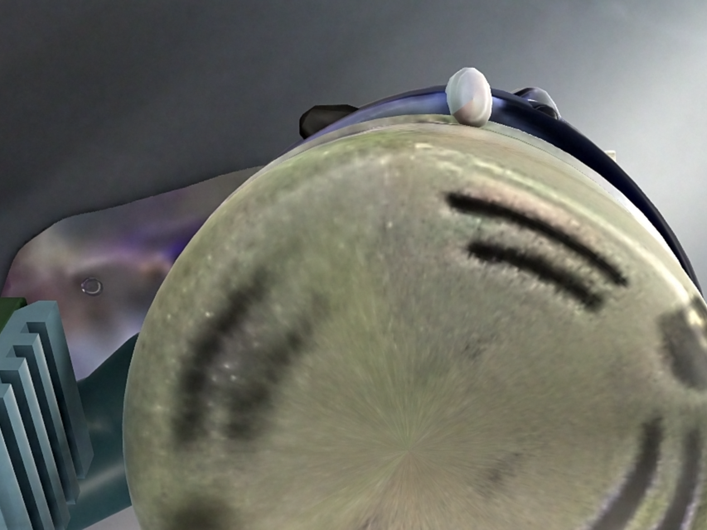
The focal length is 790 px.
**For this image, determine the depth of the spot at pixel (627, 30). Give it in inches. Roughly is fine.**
About 14 inches from the camera.

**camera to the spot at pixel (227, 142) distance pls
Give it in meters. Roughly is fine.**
About 0.27 meters.

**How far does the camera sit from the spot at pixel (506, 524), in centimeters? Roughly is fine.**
It's 8 centimeters away.

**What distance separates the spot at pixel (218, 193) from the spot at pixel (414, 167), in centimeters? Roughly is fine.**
Close to 19 centimeters.

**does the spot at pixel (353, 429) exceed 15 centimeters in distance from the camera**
No

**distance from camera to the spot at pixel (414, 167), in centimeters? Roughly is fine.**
8 centimeters from the camera.

